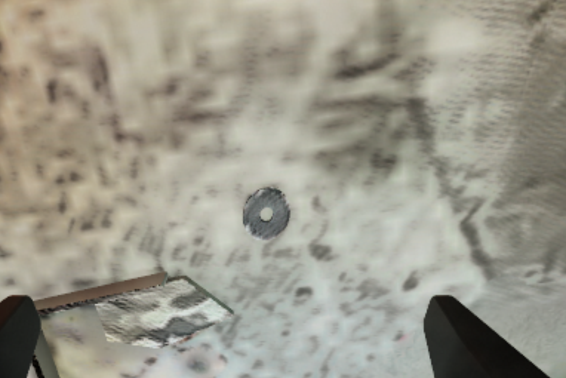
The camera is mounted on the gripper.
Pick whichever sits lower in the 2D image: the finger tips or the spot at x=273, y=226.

the finger tips

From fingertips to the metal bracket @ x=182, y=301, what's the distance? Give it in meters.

0.106

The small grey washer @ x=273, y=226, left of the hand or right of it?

right

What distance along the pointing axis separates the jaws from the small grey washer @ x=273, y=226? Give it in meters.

0.082

